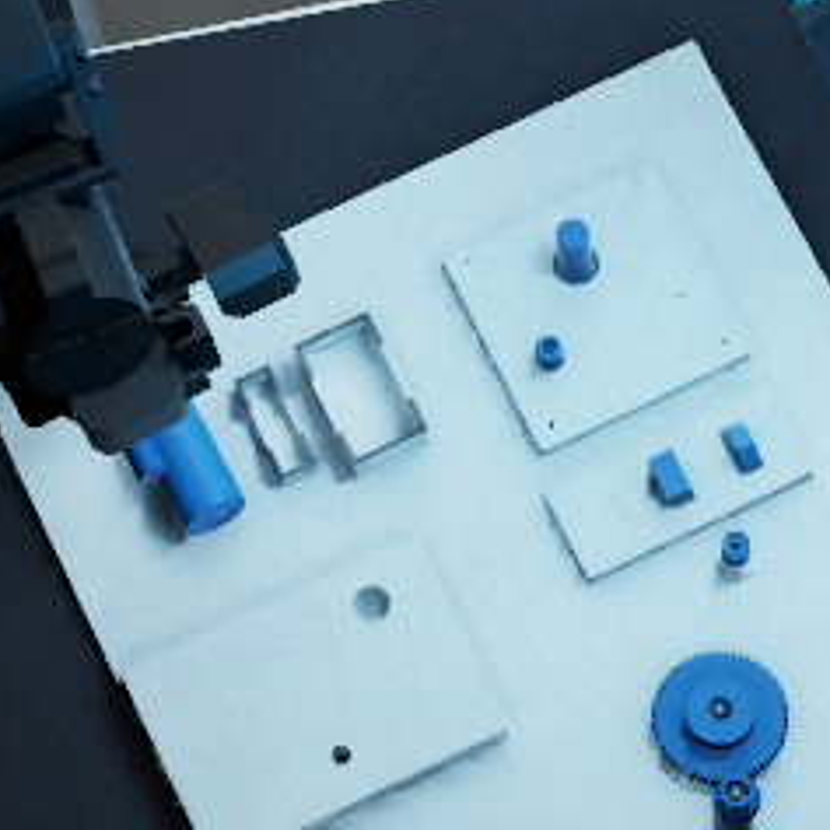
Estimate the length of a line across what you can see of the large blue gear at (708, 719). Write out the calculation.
Physical span ≈ 6.2 cm
Opposite edges: (651, 719), (787, 719)
Apparent span = 787 − 651 = 136 px
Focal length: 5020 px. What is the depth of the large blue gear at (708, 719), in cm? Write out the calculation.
Depth = focal length × physical span ÷ apparent span = 5020 × 6.2 ÷ 136 = 228.9 cm
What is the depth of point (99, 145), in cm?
208.1
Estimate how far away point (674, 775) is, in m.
2.289
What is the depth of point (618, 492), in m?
2.332
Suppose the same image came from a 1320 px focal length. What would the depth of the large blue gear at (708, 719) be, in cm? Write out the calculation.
Depth = focal length × physical span ÷ apparent span = 1320 × 6.2 ÷ 136 = 60.2 cm
